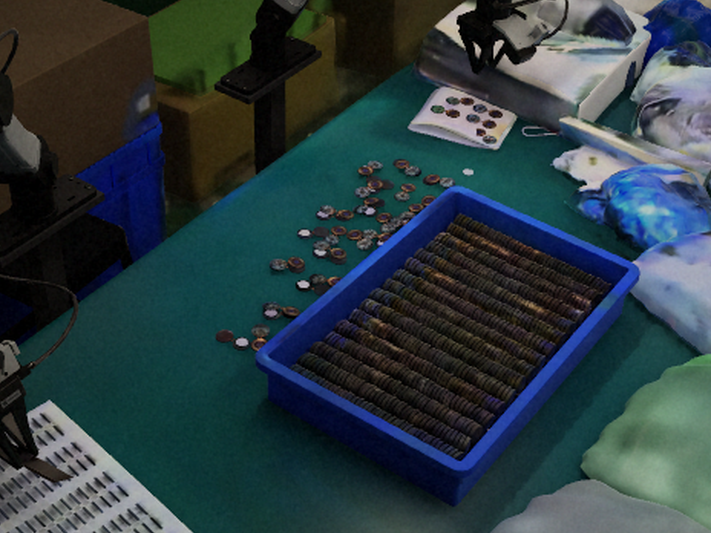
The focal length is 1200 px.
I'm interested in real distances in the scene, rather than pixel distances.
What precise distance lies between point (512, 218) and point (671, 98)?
435 millimetres

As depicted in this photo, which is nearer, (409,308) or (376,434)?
(376,434)

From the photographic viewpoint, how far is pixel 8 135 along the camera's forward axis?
1.558 meters

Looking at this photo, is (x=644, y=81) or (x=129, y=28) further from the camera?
(x=129, y=28)

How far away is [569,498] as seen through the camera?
4.486 feet

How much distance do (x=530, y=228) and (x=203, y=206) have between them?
1.670m

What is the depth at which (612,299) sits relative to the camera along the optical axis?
1596 mm

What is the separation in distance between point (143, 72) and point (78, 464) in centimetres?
149.8

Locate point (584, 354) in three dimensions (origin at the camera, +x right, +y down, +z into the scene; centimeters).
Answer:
(30.8, 11.9, 162.0)

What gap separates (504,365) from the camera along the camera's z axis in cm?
154.1

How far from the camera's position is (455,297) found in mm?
1628

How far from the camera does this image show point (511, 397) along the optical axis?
4.911 feet

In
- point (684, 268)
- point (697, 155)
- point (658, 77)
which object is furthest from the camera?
point (658, 77)

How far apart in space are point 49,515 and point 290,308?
46.5 centimetres

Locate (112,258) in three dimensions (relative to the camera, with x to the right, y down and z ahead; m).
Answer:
(-0.482, -0.017, 2.384)

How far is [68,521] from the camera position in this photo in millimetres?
1355

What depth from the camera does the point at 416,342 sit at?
1561 millimetres

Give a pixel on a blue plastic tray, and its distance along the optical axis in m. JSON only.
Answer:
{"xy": [330, 311], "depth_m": 1.586}
